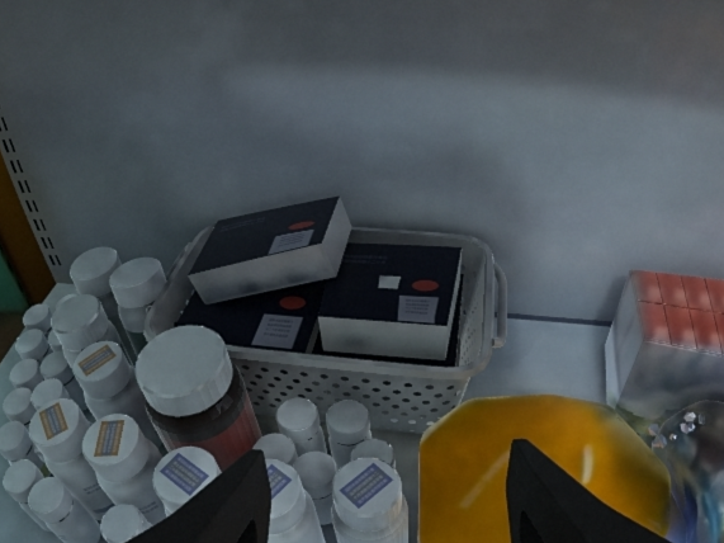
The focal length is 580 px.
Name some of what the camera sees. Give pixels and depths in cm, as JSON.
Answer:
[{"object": "white basket", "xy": [474, 256], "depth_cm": 45.0}]

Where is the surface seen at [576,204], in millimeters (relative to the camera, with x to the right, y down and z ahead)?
(164, -53, 422)

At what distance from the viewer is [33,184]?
50.6 cm

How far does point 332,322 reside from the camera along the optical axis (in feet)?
1.226

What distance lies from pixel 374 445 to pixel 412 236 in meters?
0.175

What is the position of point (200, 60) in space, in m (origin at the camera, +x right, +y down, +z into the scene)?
(-0.120, -0.157, 0.401)

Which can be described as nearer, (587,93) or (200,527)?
(200,527)

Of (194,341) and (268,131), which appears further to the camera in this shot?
(268,131)

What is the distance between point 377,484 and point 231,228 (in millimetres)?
233

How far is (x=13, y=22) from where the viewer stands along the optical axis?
39.5cm

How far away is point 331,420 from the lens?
36.4cm

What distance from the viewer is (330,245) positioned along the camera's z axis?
15.59 inches

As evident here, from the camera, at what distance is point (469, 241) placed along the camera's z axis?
44.8 cm

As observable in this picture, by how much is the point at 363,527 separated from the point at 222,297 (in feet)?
0.664

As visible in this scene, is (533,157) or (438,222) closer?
(533,157)

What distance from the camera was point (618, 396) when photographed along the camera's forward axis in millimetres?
389

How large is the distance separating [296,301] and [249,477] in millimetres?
324

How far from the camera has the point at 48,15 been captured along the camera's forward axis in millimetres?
389
